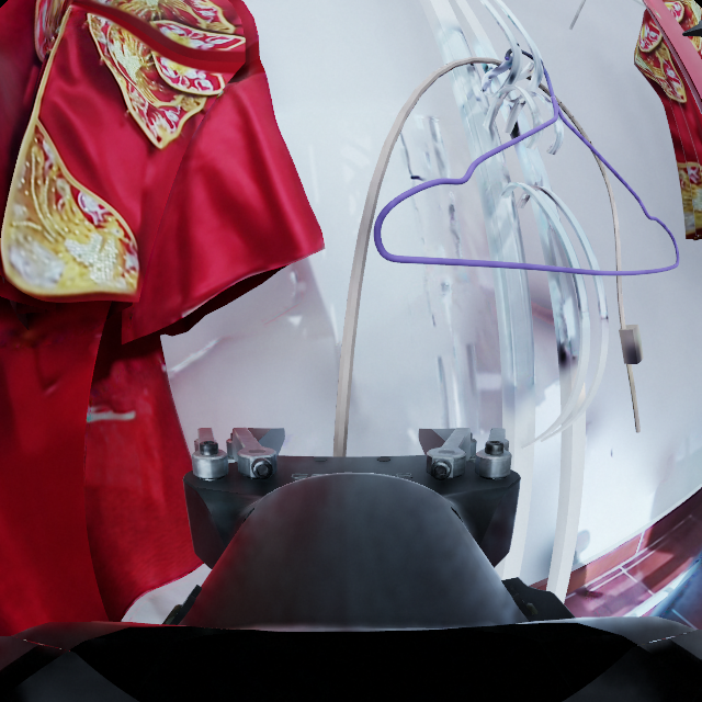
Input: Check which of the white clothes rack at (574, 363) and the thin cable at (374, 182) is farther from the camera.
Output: The white clothes rack, by depth.
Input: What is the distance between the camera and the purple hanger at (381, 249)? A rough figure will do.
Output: Around 19 centimeters.
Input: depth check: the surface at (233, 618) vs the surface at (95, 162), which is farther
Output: Looks like the surface at (95, 162).
